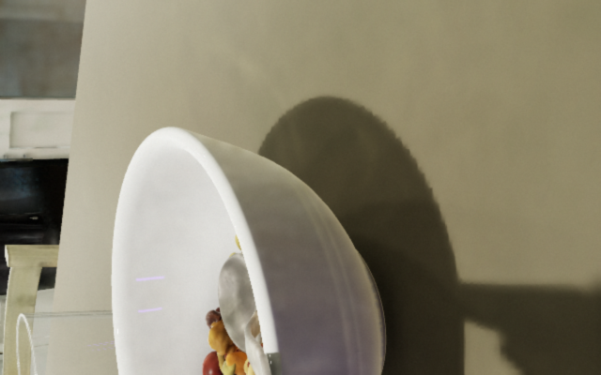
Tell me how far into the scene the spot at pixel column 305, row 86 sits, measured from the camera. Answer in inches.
Approximately 12.0 inches.
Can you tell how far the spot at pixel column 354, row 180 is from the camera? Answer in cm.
Approximately 27.7 centimetres.
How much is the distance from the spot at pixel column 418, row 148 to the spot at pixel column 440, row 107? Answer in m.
Approximately 0.018 metres.
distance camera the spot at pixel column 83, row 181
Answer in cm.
Approximately 66.8 centimetres.
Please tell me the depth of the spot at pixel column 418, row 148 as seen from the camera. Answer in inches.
Approximately 9.5 inches.
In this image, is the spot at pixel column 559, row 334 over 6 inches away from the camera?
Yep.
